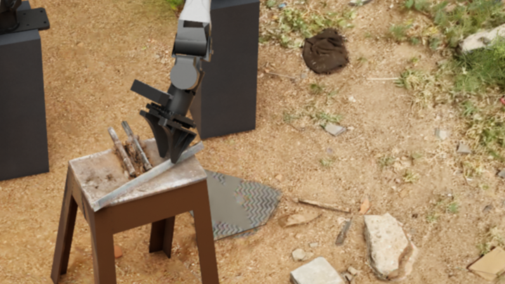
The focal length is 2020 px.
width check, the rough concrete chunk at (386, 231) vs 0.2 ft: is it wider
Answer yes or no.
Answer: yes
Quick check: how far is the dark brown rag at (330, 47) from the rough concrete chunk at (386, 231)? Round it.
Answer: 2 ft
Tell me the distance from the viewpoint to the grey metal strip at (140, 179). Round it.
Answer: 14 ft
